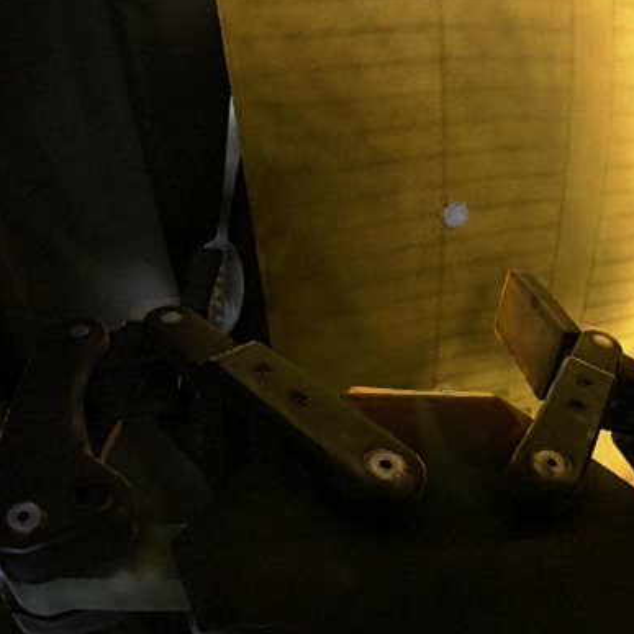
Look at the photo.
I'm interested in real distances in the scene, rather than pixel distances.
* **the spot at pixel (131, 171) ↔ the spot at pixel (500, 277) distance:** 15.5 centimetres
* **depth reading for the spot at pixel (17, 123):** 11.2 centimetres
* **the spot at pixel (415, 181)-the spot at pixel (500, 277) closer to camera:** The spot at pixel (415, 181)
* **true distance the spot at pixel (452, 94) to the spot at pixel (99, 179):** 11.9 centimetres
